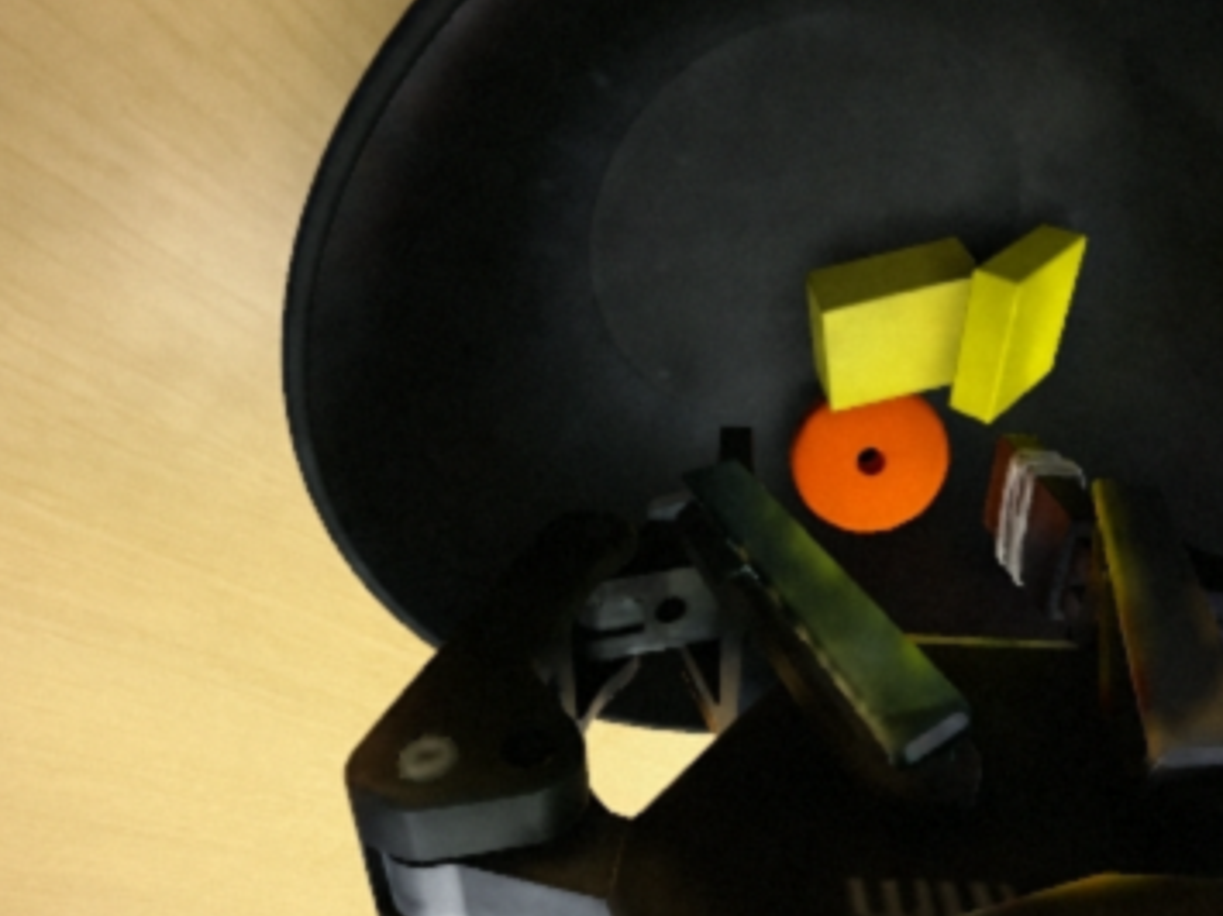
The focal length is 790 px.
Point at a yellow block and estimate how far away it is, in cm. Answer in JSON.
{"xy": [900, 339], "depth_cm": 16.3}
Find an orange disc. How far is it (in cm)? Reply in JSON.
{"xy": [883, 507], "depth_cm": 18.9}
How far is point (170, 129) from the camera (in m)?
0.133
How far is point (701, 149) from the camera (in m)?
0.144
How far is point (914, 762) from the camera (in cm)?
7.4
